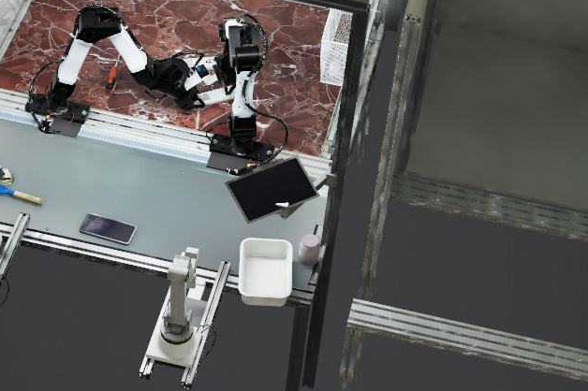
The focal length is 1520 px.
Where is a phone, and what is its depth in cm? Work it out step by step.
Position in the image: (109, 224)
Opposite edges: (82, 222), (133, 236)
Apparent size = √((133 - 82)² + (236 - 222)²) = 53 px
True size ≈ 16.3 cm
Distance = focal length · true size / apparent size = 1520 · 16.3 / 53 = 467.5 cm
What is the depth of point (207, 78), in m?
4.81
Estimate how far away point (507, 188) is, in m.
4.74
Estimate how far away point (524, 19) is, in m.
5.12
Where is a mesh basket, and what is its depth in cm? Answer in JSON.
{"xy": [331, 31], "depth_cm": 478.6}
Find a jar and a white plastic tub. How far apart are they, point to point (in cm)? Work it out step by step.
Jar: at (311, 257), depth ≈ 446.3 cm
White plastic tub: at (259, 258), depth ≈ 450.3 cm
Offset in the image plane ≈ 15.1 cm
Depth offset = 450.3 - 446.3 = 4.0 cm
Total distance = √(offset in the image plane² + depth offset²) = √(15.1² + 4.0²) = 15.6 cm
